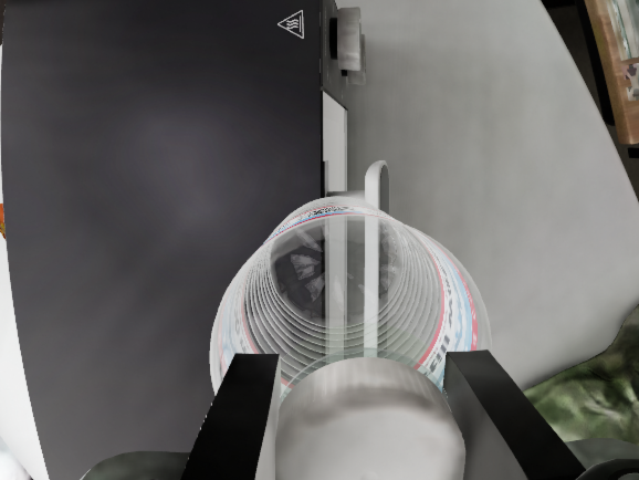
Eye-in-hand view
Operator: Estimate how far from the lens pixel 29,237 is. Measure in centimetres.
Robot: 29 cm.
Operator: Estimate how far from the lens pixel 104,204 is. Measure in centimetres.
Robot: 28 cm.
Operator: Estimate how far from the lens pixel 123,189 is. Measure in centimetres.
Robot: 28 cm.
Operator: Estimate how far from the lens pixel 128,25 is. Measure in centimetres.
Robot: 26 cm.
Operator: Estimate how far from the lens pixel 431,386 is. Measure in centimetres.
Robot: 7 cm.
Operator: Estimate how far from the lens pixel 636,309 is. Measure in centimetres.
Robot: 51 cm.
